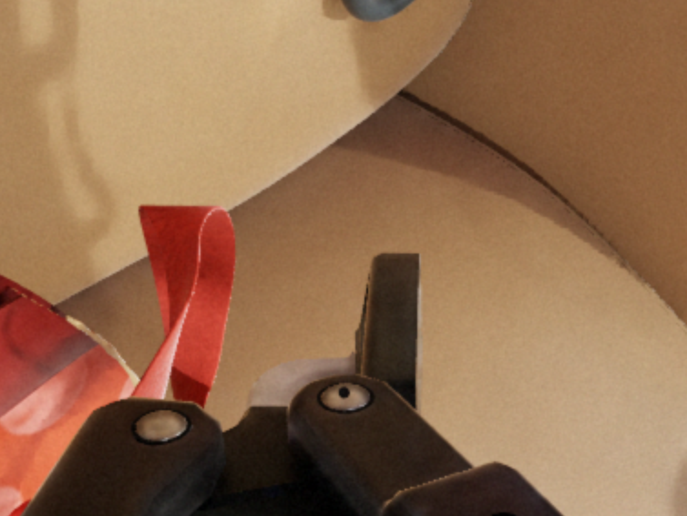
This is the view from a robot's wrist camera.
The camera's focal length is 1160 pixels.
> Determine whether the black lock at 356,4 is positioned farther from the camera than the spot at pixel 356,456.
Yes.
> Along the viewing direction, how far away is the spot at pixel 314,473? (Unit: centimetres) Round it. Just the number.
11
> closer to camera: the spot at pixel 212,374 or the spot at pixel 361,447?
spot at pixel 361,447
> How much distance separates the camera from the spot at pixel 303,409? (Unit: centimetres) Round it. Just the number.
12
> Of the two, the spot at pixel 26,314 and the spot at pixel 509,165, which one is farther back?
spot at pixel 509,165
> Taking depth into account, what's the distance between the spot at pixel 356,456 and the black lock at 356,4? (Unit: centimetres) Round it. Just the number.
56
